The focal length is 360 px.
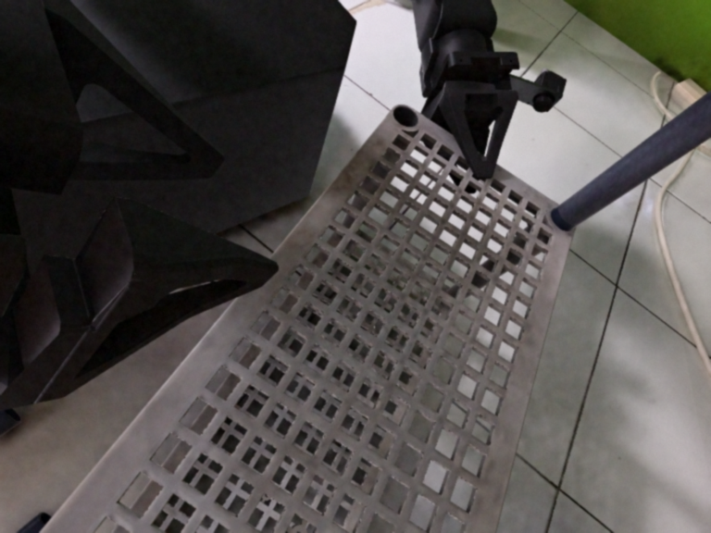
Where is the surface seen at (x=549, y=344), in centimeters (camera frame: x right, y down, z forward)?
(31.3, 12.6, 58.3)

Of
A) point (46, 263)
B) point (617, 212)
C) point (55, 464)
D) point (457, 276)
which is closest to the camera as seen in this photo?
point (46, 263)

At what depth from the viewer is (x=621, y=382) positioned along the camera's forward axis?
591 millimetres

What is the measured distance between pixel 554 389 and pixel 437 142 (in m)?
0.43

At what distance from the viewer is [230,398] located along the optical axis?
199 mm

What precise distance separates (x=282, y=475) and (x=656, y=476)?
547 millimetres

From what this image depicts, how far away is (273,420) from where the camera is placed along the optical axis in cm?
42.3

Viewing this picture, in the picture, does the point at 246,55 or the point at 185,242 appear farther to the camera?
the point at 246,55

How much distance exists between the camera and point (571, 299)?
2.103ft

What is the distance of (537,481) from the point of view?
1.577 ft

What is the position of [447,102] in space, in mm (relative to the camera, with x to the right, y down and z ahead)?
(81, -144, 317)

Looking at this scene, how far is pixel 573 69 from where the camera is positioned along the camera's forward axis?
1.03 m

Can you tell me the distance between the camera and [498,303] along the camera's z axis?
0.28m

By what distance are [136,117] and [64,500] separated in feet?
1.18

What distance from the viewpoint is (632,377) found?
60.3 cm

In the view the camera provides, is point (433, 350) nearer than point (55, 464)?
Yes

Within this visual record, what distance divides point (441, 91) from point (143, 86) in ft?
0.92
